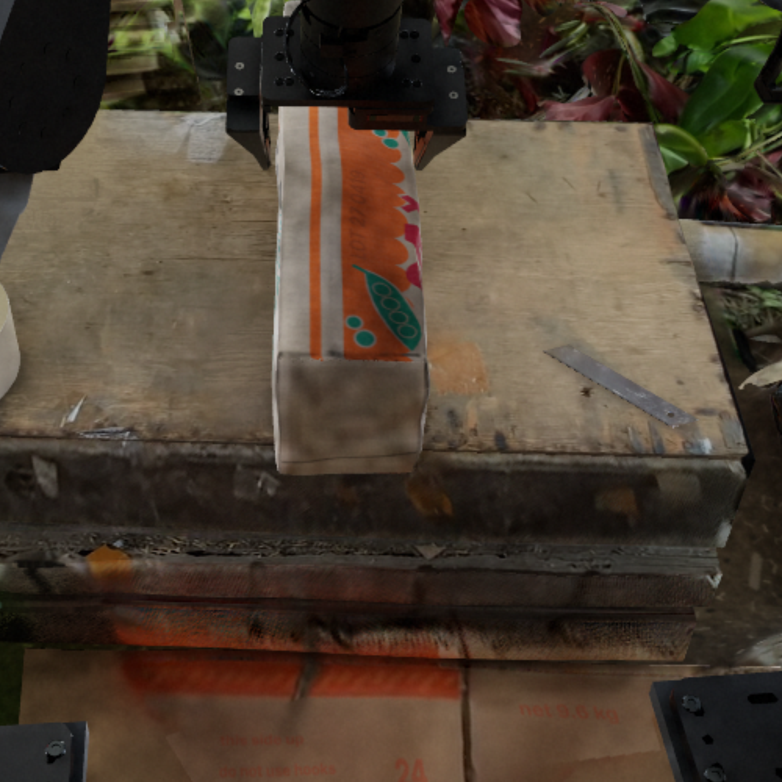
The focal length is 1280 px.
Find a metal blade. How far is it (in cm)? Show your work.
Pixel: (646, 402)
Edge pixels: (555, 348), (685, 423)
Size in pixels = √((685 − 555)² + (423 − 348)²) = 150 px
Real size ≈ 9.9 cm
Distance from the camera = focal length × real size / size in pixels = 1280 × 9.9 / 150 = 84.5 cm
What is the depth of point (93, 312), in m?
0.887
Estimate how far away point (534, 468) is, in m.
0.800
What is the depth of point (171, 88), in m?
1.498
